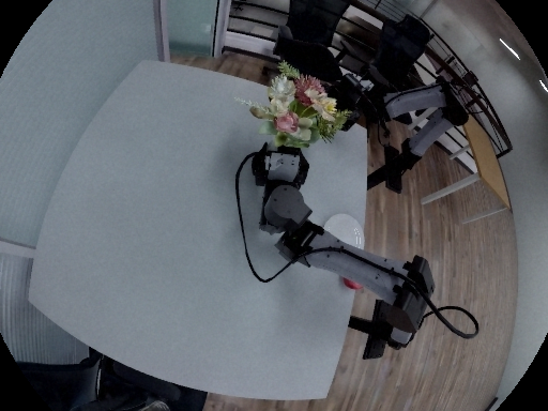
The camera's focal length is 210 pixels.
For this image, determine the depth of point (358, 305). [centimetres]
131.4
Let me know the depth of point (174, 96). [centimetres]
59.3
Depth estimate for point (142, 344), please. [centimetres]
37.4
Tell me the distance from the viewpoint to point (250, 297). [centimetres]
48.9
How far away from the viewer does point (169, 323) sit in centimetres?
41.4
